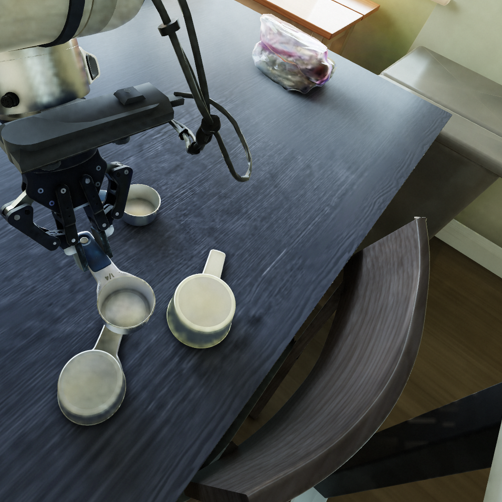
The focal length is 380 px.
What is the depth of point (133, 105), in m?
0.305
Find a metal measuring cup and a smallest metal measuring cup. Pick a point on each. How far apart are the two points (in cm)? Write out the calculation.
Metal measuring cup: at (87, 380), depth ≈ 40.4 cm
Smallest metal measuring cup: at (128, 300), depth ≈ 42.9 cm
Offset in the image plane ≈ 8.7 cm
Depth offset = 42.9 - 40.4 = 2.5 cm
Straight-line distance = √(offset in the image plane² + depth offset²) = √(8.7² + 2.5²) = 9.1 cm
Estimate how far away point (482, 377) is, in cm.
138.0
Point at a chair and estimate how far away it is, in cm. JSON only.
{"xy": [350, 367], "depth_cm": 46.6}
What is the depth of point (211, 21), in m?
1.092
